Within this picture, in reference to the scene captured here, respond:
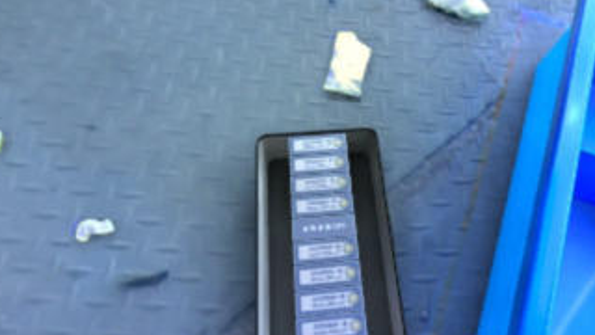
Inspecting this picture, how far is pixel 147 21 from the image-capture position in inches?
15.76

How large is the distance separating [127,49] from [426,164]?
32.3 centimetres

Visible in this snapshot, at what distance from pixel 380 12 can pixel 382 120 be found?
0.451ft

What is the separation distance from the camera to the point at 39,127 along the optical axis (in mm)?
363

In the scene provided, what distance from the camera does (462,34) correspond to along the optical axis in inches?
14.29

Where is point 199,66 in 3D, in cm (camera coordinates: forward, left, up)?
(37.4, 9.1, 10.4)

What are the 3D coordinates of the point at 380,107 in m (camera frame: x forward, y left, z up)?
(0.340, -0.087, 0.061)

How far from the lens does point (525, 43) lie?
351 mm

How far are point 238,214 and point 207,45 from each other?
18.6 centimetres

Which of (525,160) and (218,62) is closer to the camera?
(525,160)

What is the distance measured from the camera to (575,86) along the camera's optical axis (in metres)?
0.217

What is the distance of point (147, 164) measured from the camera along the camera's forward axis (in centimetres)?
34.0

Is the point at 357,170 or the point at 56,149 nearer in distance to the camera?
the point at 357,170

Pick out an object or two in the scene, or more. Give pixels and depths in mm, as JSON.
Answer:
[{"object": "white paper scrap", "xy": [341, 69], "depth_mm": 355}, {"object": "small box", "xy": [341, 328], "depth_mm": 231}]

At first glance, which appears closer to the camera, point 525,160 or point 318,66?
point 525,160

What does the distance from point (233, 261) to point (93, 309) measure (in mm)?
107

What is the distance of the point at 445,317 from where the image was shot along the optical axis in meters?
0.269

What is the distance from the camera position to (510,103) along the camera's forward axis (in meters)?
0.328
